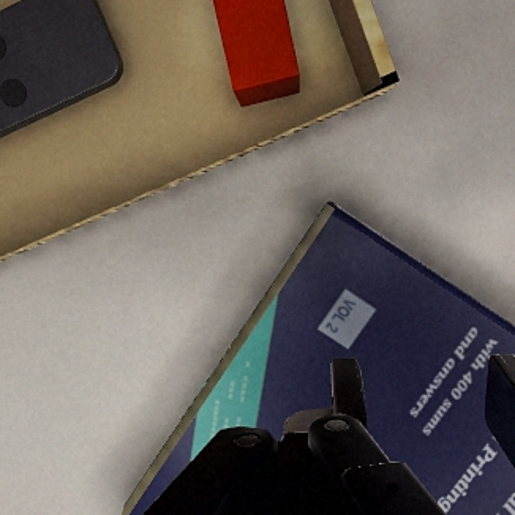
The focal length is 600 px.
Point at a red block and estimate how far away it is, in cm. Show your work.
Pixel: (258, 65)
Edge pixels: (224, 48), (290, 34)
Span in pixels = √((290 - 224)² + (48 - 34)²) = 67 px
Physical span ≈ 2.7 cm
Distance from the camera = focal length · physical span / span in pixels = 600 · 2.7 / 67 = 24.2 cm
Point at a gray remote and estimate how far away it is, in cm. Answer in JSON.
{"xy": [21, 67], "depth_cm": 27.0}
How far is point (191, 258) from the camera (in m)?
0.29
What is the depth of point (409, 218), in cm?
28.5
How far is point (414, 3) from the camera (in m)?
0.27
